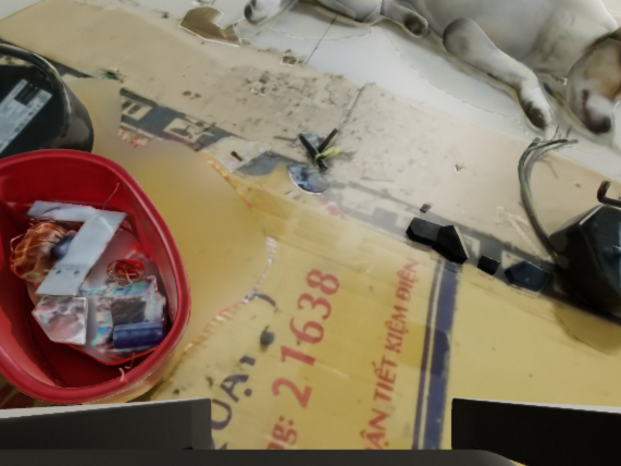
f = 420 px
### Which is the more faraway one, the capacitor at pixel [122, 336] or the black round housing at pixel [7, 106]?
From the camera's viewpoint, the farther of the capacitor at pixel [122, 336] and the black round housing at pixel [7, 106] is the black round housing.

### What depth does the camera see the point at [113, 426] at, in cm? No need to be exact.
Seen from the camera, the point at [113, 426] lies at a depth of 6 centimeters.

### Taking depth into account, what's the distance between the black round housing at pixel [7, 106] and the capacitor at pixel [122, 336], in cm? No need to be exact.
The distance separating the black round housing at pixel [7, 106] and the capacitor at pixel [122, 336] is roughly 24 centimeters.

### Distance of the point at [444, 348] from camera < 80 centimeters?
Yes.

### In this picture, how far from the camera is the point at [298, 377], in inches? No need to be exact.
Looking through the camera, the point at [298, 377] is about 14 inches away.

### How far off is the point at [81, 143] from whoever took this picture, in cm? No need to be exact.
The point at [81, 143] is at a depth of 40 centimeters.

